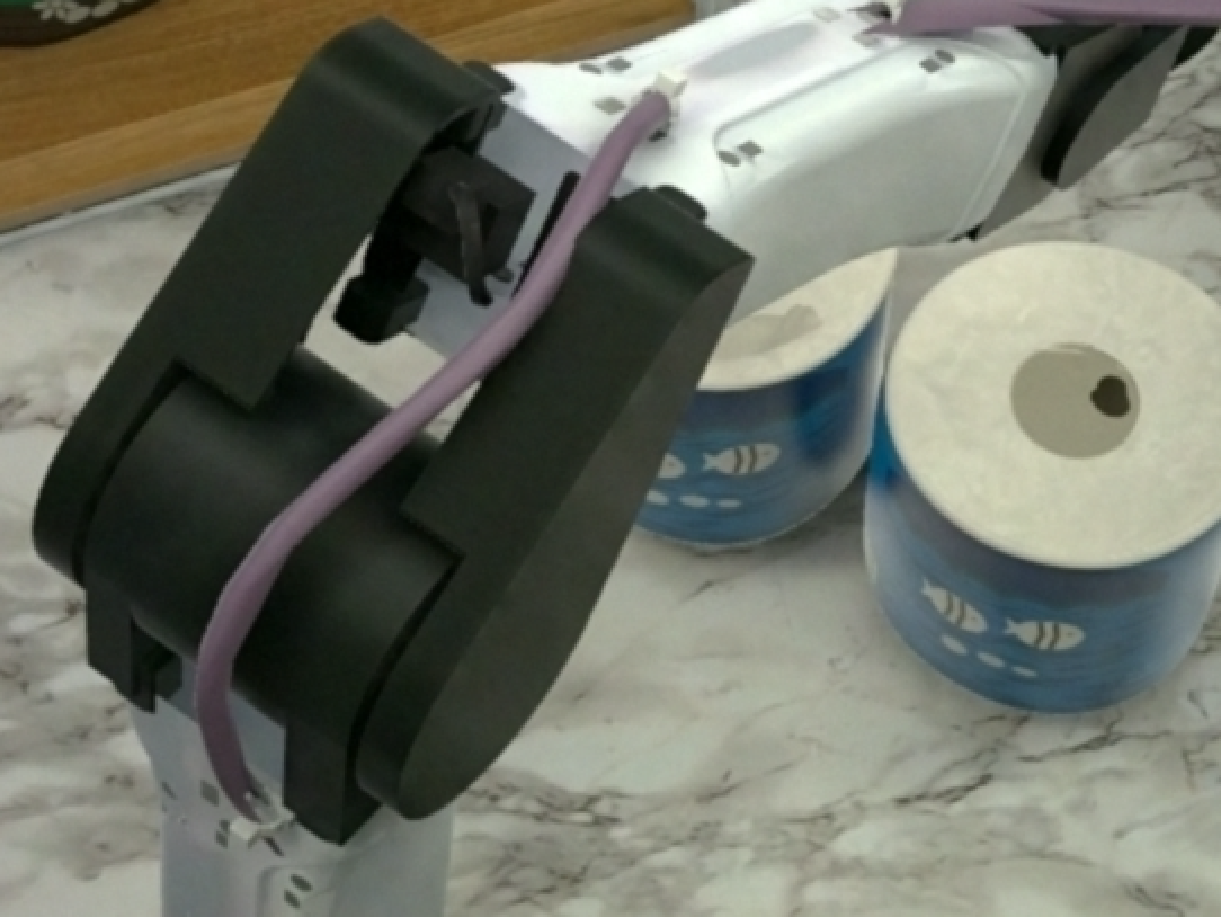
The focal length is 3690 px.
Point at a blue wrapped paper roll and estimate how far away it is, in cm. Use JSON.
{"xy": [1030, 449], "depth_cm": 107.2}
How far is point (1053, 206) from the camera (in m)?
1.240
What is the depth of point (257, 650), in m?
0.687
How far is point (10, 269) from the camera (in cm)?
118.6
